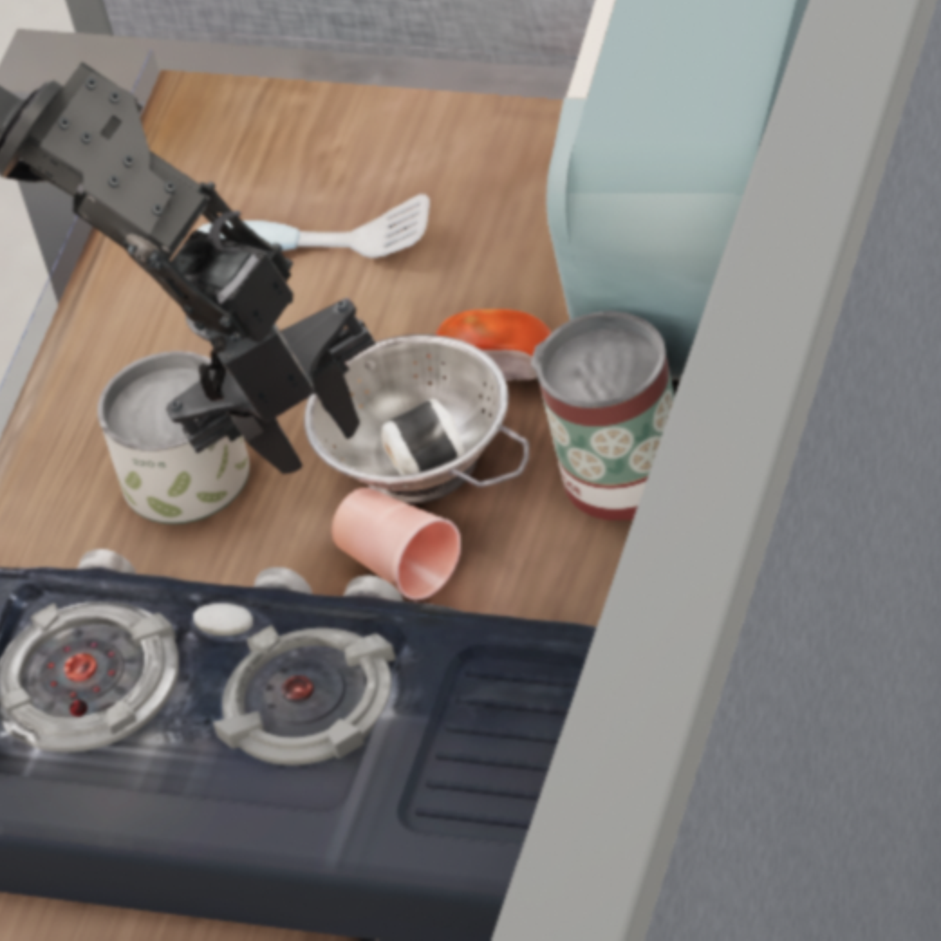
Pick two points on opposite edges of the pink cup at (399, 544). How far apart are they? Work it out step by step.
Actual span ≈ 6.2 cm
Edges: (336, 513), (453, 571)
Span in pixels = √((453 − 336)² + (571 − 513)²) = 131 px
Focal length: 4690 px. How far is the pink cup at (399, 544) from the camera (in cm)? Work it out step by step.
Distance = focal length × actual span ÷ span in pixels = 4690 × 6.2 ÷ 131 = 222.0 cm
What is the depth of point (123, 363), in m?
2.37
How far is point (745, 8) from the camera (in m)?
2.25
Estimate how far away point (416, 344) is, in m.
2.29
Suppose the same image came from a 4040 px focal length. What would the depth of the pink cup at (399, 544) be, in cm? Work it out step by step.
Distance = focal length × actual span ÷ span in pixels = 4040 × 6.2 ÷ 131 = 191.2 cm
